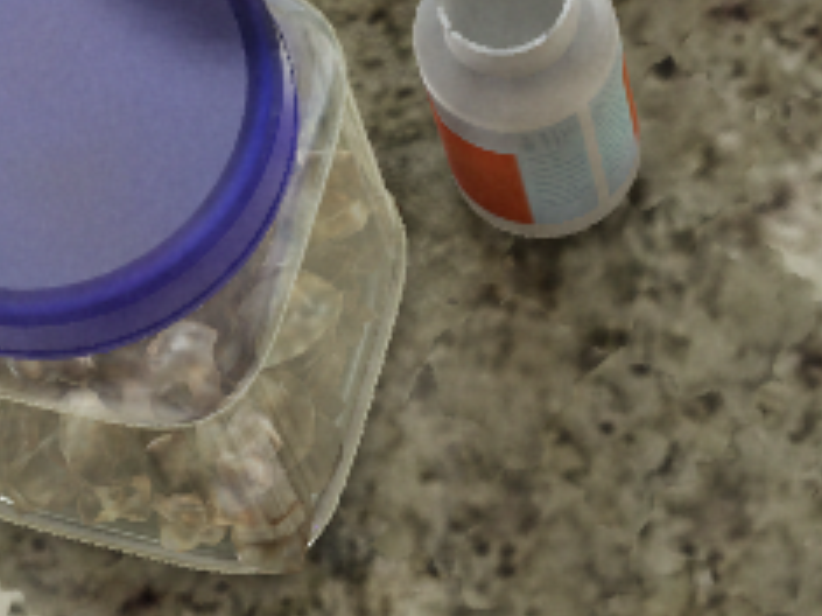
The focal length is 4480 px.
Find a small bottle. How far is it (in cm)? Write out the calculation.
Location: (554, 110)
Endpoints: (433, 112), (622, 53)
Size in the image = √((622 − 433)² + (112 − 53)²) = 198 px
Actual size ≈ 5.0 cm
Distance from the camera = focal length × actual size ÷ size in the image = 4480 × 5.0 ÷ 198 = 113.1 cm
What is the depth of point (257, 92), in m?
1.028
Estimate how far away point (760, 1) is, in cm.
119.7
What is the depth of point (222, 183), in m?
1.021
